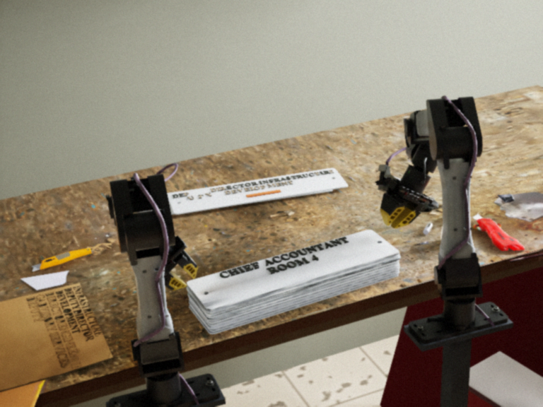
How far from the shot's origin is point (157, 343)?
165.3 centimetres

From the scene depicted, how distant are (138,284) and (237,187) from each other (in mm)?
952

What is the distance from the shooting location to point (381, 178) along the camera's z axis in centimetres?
215.3

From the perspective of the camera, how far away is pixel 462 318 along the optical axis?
1866mm

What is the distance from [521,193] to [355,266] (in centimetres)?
63.7

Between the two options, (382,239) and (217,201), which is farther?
(217,201)

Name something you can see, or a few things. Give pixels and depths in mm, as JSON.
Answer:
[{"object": "white sign board", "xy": [303, 180], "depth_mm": 2529}, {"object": "yellow utility knife", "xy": [86, 251], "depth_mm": 2235}, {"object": "brown cardboard stencil", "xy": [39, 321], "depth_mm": 1978}]

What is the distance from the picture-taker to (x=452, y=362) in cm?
192.4

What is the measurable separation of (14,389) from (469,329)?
0.906 meters

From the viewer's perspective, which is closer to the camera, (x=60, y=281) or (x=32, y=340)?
(x=32, y=340)

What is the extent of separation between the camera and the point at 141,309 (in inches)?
63.45

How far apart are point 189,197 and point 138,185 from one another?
91.2cm

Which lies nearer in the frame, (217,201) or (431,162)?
(431,162)

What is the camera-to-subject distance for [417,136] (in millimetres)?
2031

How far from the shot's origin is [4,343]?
191.1 cm

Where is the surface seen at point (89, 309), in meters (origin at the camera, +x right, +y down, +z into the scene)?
(-0.395, 0.229, 2.010)

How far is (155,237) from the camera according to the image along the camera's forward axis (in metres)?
1.518

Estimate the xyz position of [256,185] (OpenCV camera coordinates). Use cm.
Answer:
(-4.1, -4.9, 251.4)
